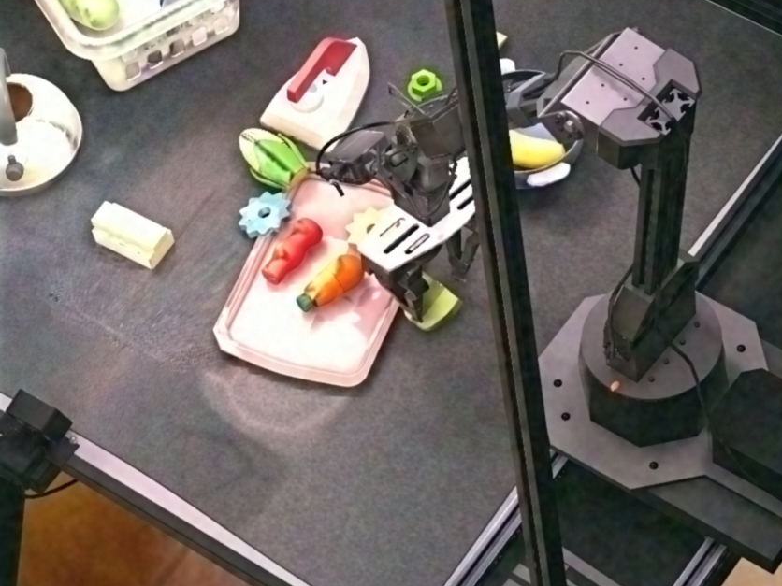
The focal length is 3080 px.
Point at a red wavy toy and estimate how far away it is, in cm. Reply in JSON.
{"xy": [289, 259], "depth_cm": 288.6}
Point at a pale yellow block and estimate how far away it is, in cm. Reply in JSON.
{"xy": [149, 239], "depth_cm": 290.5}
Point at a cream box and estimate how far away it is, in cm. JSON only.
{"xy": [130, 250], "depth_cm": 291.7}
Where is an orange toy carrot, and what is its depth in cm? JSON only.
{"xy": [334, 275], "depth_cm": 286.3}
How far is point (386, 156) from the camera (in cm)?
271.0
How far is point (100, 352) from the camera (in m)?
2.880
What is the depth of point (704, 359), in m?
2.675
